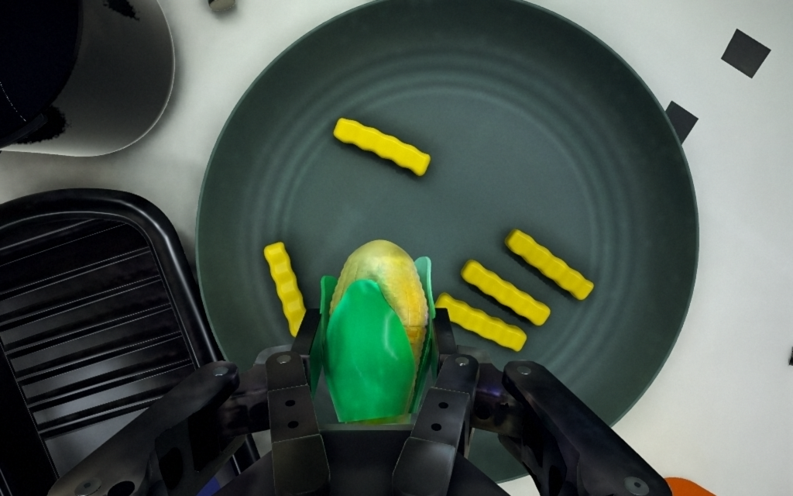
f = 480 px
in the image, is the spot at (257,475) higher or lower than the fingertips Lower.
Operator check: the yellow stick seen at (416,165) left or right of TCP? Right.
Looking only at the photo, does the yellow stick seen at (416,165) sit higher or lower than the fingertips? Higher.
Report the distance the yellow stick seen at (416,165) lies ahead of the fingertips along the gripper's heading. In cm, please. 6.9 cm.
